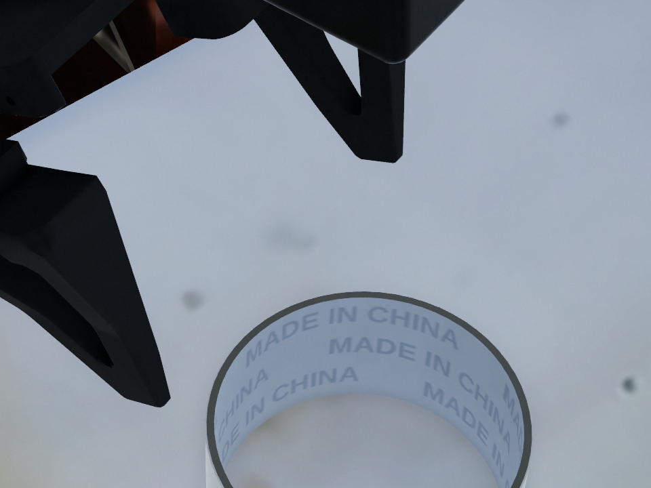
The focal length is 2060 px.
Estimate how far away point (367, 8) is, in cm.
37.0
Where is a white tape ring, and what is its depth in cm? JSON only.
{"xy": [323, 350], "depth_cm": 54.6}
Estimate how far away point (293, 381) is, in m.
0.553
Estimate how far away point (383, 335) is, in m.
0.542
